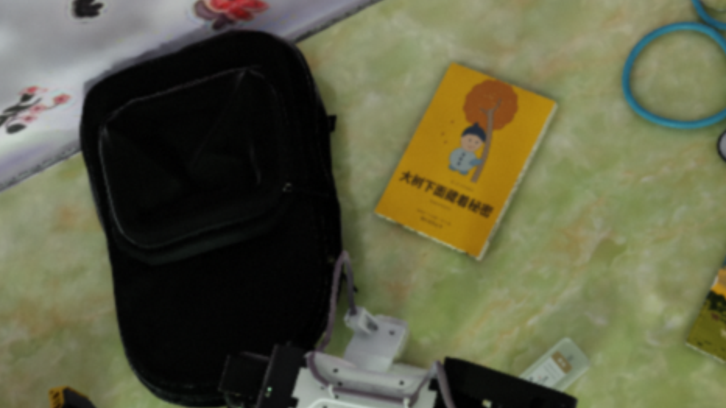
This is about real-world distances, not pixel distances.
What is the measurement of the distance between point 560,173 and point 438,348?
24.4 cm

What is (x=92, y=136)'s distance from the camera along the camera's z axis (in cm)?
163.1

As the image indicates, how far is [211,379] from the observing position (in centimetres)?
149.7

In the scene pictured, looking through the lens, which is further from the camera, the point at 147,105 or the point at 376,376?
the point at 147,105

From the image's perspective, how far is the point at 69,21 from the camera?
153.9 centimetres

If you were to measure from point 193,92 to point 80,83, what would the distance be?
0.159 meters

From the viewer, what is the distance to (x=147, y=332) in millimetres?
1552

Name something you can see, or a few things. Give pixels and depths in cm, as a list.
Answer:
- yellow book (502, 139): 153.9 cm

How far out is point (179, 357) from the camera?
1524 millimetres

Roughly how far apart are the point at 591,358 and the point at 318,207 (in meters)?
0.354

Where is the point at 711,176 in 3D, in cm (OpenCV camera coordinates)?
(38.9, -3.0, 146.4)

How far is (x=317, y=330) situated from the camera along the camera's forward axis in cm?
148.9

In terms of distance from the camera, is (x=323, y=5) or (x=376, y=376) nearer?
(x=376, y=376)

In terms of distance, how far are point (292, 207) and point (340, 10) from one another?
29.8 centimetres

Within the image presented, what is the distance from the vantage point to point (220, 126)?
1567 mm

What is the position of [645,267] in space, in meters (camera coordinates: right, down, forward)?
(0.313, 0.070, 1.456)

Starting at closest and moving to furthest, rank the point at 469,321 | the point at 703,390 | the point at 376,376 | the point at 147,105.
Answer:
the point at 376,376
the point at 703,390
the point at 469,321
the point at 147,105

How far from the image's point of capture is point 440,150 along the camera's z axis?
5.116 ft
